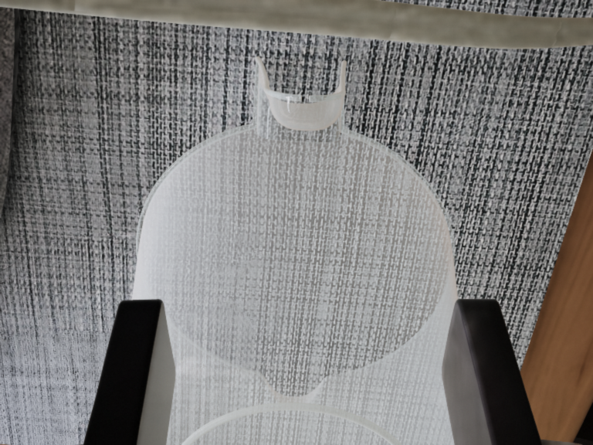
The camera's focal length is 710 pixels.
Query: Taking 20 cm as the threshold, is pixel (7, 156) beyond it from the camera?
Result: yes
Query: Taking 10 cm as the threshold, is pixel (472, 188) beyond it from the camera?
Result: yes
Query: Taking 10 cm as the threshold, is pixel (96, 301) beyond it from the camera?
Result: yes
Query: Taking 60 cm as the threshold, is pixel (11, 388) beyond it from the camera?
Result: no
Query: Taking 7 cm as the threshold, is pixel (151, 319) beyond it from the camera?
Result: yes
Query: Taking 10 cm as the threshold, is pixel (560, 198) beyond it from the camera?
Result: yes
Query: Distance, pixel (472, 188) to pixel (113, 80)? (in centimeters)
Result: around 14.5 cm
